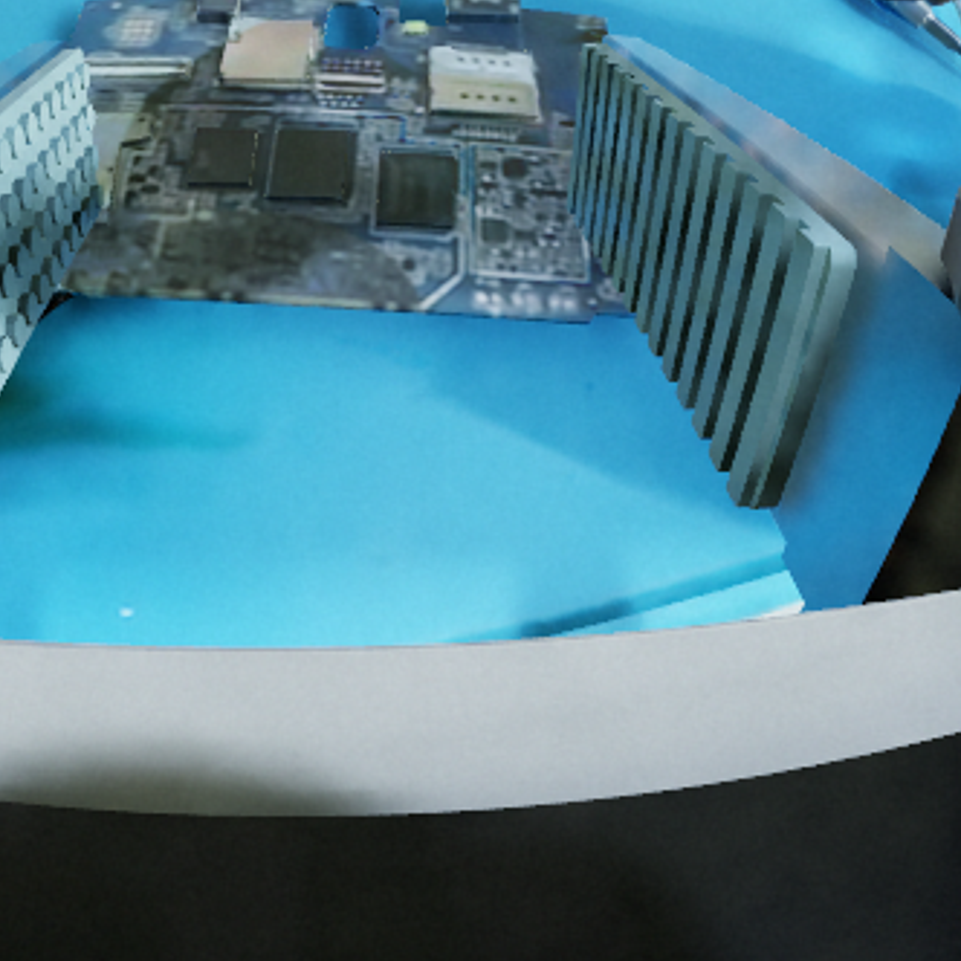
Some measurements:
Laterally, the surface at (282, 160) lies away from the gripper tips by 0.8 cm left.
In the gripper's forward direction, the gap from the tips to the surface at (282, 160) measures 1.7 cm.
